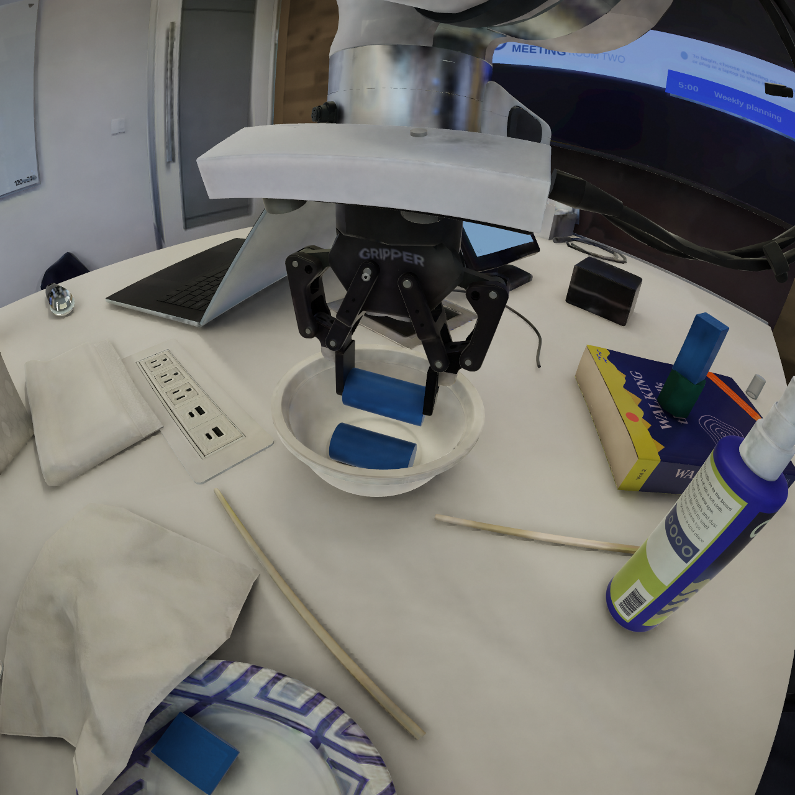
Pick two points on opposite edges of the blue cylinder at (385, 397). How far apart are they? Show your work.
Actual size ≈ 2.9 cm
Edge pixels: (380, 415), (391, 377)
Apparent size = √((391 − 380)² + (415 − 377)²) = 40 px
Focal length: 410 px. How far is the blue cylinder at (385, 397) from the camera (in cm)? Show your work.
Depth = focal length × actual size / apparent size = 410 × 2.9 / 40 = 29.7 cm
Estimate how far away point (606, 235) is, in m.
1.150
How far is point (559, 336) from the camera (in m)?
0.549
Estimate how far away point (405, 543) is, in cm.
26.7
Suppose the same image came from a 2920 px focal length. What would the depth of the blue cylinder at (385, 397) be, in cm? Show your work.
Depth = focal length × actual size / apparent size = 2920 × 2.9 / 40 = 211.7 cm
